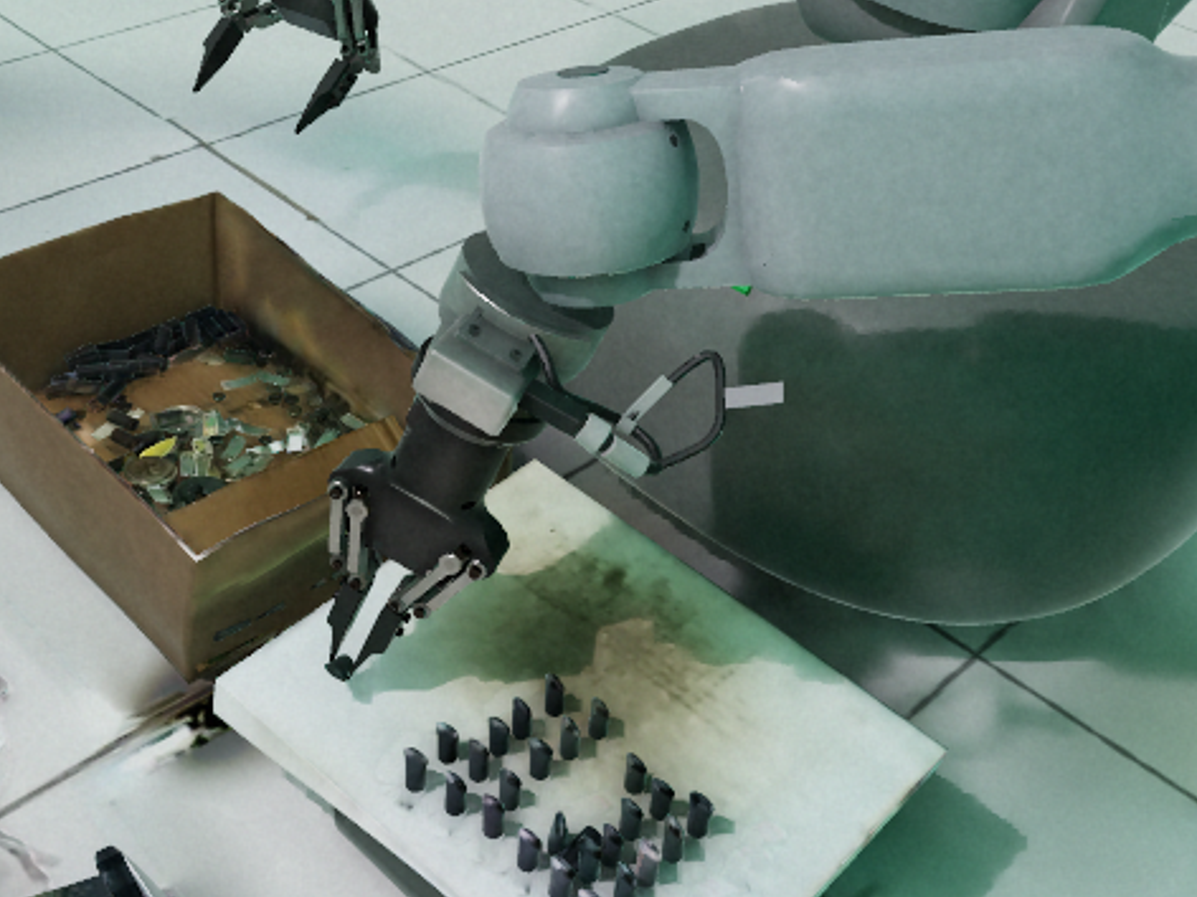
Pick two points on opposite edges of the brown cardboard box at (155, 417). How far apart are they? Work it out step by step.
Actual size ≈ 28.9 cm
Opposite edges: (40, 527), (314, 266)
Size in the image = √((314 - 40)² + (527 - 266)²) = 378 px
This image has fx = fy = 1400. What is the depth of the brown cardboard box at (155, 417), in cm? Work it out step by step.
Distance from the camera = focal length · actual size / size in the image = 1400 · 28.9 / 378 = 107.0 cm
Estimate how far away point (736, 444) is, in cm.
88.1
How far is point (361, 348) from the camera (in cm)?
110.8
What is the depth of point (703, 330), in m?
0.873
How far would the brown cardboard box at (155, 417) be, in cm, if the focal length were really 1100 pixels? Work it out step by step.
Distance from the camera = focal length · actual size / size in the image = 1100 · 28.9 / 378 = 84.1 cm
